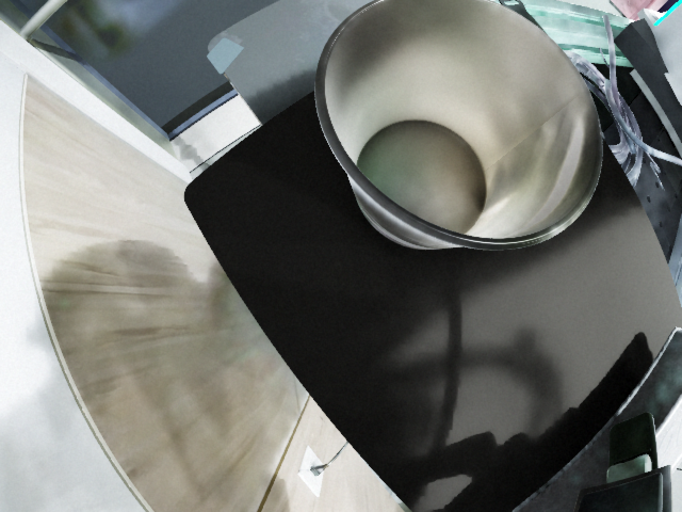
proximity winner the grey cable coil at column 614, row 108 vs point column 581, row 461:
Point column 581, row 461.
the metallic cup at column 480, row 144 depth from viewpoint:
0.11 metres.
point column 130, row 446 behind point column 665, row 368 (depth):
0.19 metres.
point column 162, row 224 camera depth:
0.71 metres.
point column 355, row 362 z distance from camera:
0.12 metres.
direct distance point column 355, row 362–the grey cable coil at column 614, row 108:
0.23 metres.
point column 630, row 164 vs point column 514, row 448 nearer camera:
Point column 514, row 448.
